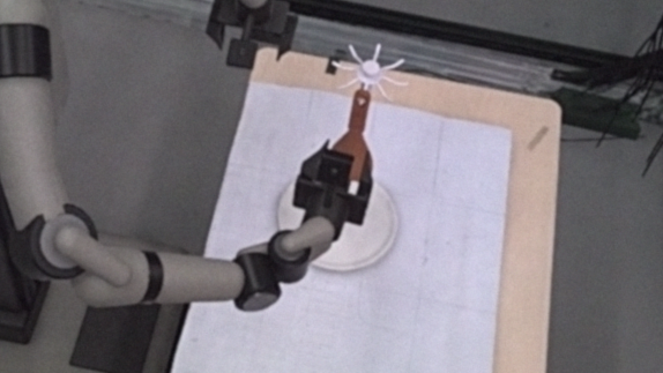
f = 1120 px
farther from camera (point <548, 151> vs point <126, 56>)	point <126, 56>
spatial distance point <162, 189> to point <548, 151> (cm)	102
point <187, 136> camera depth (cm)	283
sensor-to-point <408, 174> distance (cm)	204
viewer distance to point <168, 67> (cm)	294
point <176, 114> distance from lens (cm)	286
